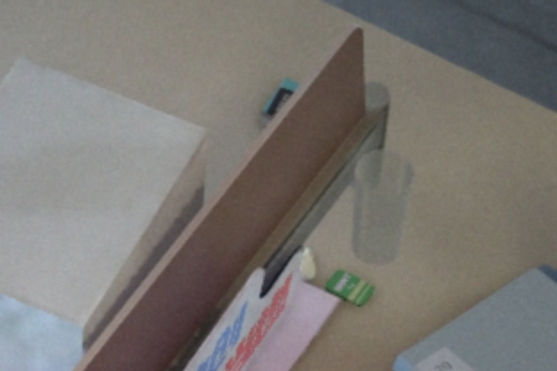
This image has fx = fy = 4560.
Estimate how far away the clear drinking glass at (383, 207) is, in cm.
480.9
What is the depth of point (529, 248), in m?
4.895
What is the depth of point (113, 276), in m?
4.497
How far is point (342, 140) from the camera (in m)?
4.806
